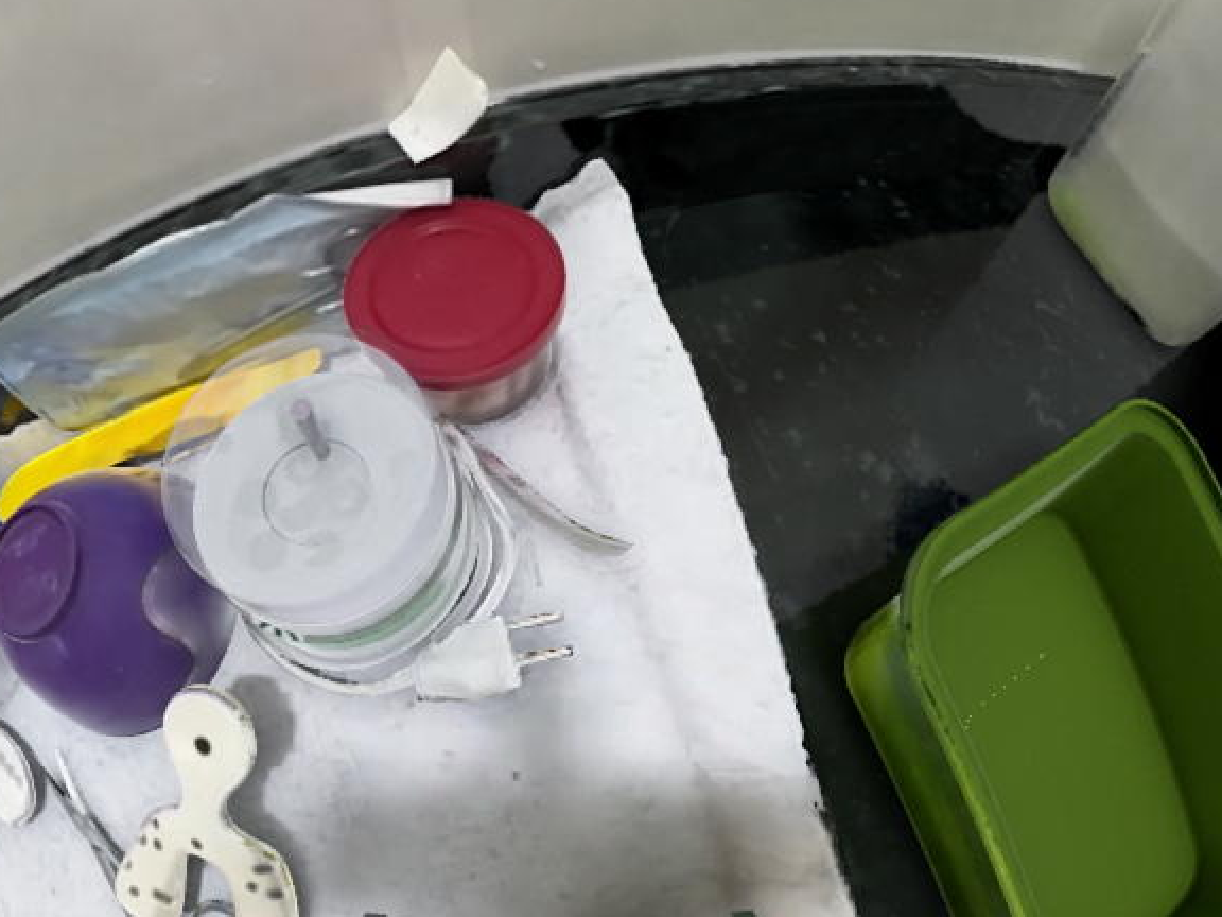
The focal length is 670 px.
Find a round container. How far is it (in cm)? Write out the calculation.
Position in the image: (489, 665)
Endpoints: (290, 675), (513, 530)
Apparent span = √((513 - 290)² + (675 - 530)²) = 266 px
Real span ≈ 9.1 cm
Distance = focal length × real span / apparent span = 670 × 9.1 / 266 = 22.9 cm
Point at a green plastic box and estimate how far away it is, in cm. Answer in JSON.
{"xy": [1049, 648], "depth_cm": 20.0}
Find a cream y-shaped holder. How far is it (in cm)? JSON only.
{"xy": [155, 854], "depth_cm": 18.3}
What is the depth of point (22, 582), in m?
0.18
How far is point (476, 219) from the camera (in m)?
0.21
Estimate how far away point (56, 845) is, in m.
0.20
